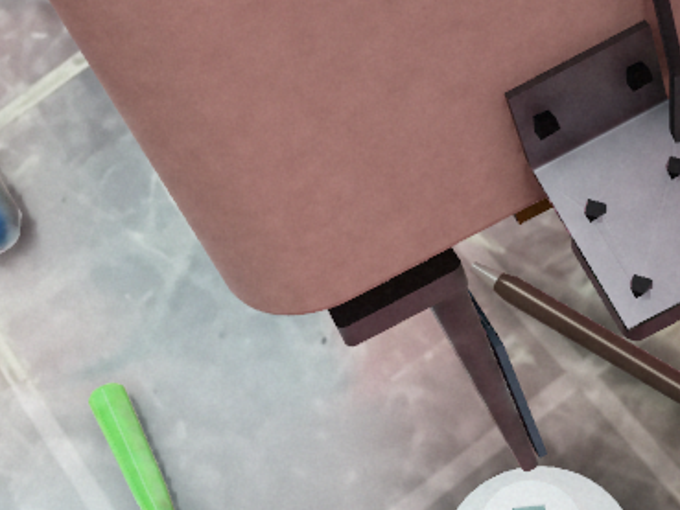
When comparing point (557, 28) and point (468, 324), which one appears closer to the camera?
point (557, 28)

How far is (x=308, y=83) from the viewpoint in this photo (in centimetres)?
25.6

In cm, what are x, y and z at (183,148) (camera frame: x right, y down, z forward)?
(-2.6, -1.8, 26.1)

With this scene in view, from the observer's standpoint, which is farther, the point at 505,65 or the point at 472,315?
the point at 472,315

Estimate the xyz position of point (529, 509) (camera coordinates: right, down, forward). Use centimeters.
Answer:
(5.7, 7.6, 46.8)

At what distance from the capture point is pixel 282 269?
0.928ft

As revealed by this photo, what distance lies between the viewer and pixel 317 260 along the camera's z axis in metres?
0.282

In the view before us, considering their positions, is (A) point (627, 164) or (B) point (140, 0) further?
(A) point (627, 164)

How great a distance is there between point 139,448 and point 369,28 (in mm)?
267

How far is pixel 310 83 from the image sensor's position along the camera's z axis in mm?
256

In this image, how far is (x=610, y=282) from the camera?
0.890 feet

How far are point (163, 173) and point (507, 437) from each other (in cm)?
11.7

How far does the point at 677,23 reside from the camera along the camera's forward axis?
27.6 centimetres

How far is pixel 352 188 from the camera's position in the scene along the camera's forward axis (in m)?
0.274

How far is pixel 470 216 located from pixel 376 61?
0.043 metres

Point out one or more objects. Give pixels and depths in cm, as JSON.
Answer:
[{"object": "green handled screwdriver", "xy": [129, 444], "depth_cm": 49.3}, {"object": "dark brown rod", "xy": [527, 293], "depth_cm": 49.3}]

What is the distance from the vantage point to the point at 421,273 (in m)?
0.303

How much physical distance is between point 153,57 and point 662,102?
9.3 centimetres
